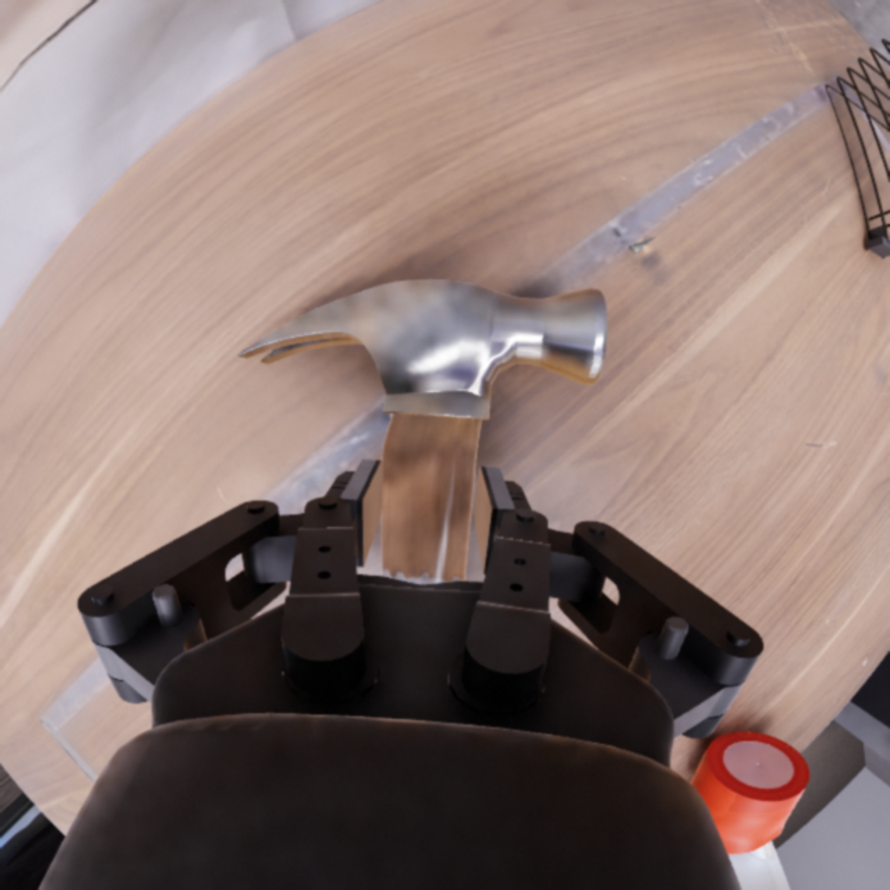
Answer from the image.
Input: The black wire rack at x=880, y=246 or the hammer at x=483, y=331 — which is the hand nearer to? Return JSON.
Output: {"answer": "hammer"}
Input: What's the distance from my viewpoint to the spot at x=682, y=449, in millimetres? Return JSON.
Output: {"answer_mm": 235}
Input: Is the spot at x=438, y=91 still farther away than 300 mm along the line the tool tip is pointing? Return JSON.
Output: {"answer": false}
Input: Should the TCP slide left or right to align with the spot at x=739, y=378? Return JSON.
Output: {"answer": "right"}
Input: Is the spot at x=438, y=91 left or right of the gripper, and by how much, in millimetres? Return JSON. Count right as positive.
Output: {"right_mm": 2}
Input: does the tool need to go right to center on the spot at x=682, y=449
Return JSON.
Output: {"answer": true}
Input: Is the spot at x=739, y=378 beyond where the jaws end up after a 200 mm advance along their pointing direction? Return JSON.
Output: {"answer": false}
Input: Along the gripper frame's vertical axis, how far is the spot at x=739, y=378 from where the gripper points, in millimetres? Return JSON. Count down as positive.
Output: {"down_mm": -32}
